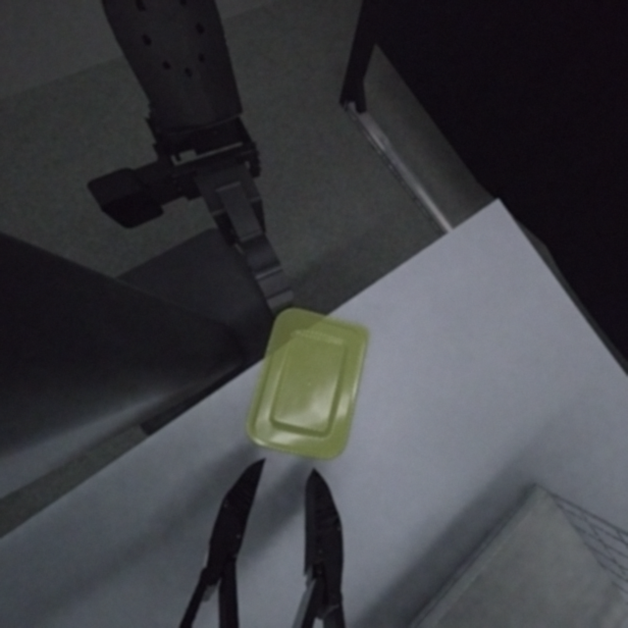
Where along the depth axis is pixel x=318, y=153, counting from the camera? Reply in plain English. Somewhere near 102.8 centimeters.
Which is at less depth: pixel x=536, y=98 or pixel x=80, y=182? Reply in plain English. Pixel x=536, y=98 is closer to the camera.
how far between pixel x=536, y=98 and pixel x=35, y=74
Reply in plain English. ~183.3 centimeters
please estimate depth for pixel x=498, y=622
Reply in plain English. It's roughly 22.6 centimeters from the lens.
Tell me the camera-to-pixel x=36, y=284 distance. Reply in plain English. Somewhere near 12.9 centimeters.
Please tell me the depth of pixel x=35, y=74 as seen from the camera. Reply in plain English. Pixel x=35, y=74 sits about 90.5 centimeters away.
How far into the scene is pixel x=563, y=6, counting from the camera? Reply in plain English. Close to 55.5 centimeters.
